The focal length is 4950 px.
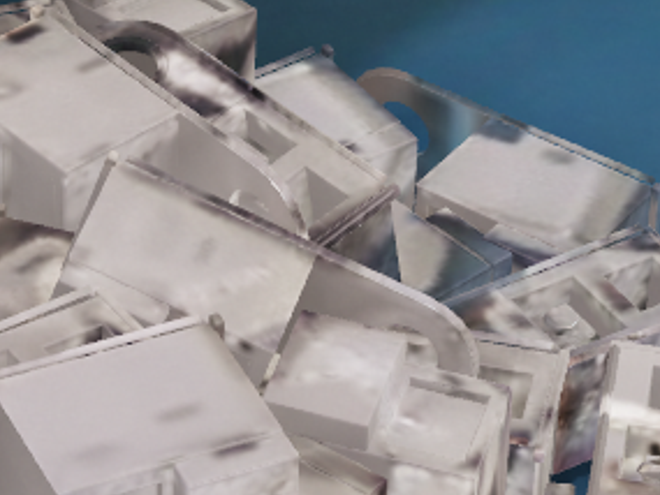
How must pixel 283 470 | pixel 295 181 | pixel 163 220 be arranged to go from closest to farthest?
pixel 283 470 → pixel 163 220 → pixel 295 181

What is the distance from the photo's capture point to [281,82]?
625 mm

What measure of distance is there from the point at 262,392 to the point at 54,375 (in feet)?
0.220

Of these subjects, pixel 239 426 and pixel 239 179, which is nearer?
pixel 239 426

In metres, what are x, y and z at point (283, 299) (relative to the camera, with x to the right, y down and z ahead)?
(-0.005, 0.006, 0.525)

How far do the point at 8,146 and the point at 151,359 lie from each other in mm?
83

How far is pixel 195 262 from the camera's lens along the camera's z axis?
52.5 cm

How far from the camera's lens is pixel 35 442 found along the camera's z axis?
1.553ft

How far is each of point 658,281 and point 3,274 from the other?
0.094m

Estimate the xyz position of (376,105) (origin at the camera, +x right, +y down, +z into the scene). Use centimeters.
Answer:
(0.6, -1.8, 62.2)

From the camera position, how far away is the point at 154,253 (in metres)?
0.523

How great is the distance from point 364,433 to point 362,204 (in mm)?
56

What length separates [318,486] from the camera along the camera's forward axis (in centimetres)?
51.5

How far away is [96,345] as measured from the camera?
19.06 inches

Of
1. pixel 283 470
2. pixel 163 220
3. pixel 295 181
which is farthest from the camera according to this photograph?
pixel 295 181

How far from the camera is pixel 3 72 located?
56.6cm

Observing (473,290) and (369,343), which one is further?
(473,290)

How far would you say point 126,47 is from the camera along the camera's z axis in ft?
1.935

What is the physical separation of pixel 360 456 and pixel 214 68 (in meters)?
0.080

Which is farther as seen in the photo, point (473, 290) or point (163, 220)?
point (473, 290)

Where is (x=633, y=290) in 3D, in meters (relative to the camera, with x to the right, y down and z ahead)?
(0.037, 0.005, 0.599)

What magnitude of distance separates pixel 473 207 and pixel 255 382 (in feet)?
0.296

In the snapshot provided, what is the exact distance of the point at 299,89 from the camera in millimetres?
624
